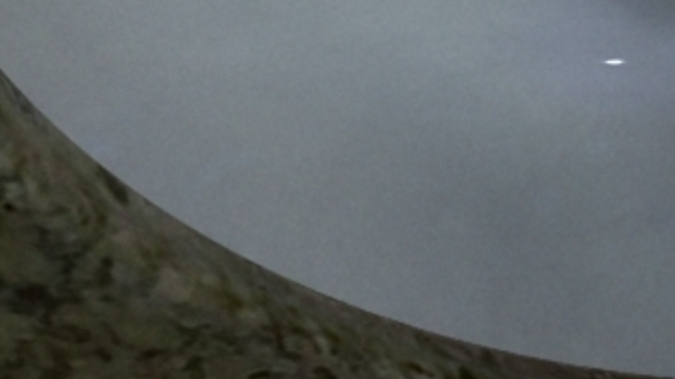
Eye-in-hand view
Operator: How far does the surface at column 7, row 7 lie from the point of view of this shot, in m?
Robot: 0.328m.
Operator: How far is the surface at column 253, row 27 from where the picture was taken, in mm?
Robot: 397mm.
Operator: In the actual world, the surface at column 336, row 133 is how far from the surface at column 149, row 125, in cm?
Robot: 6.6cm.
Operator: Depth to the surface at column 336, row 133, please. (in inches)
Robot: 16.0in.
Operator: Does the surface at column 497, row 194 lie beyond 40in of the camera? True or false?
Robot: False.
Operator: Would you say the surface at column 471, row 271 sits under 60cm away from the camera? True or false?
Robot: True.
